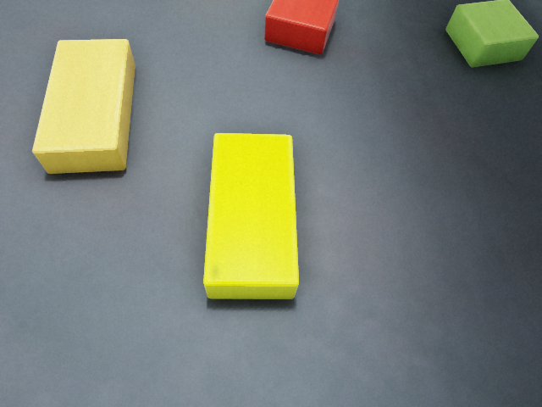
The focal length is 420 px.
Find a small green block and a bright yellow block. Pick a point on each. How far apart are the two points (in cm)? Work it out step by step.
Small green block: pixel (511, 42), depth ≈ 20.0 cm
Bright yellow block: pixel (251, 246), depth ≈ 13.7 cm
Difference across the image ≈ 15.1 cm
Depth difference = 20.0 - 13.7 = 6.3 cm
Straight-line distance = √(difference across the image² + depth difference²) = √(15.1² + 6.3²) = 16.4 cm
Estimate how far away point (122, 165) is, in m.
0.16
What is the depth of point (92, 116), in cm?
16.1
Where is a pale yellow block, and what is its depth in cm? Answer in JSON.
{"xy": [88, 69], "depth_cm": 17.4}
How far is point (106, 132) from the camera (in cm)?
15.8
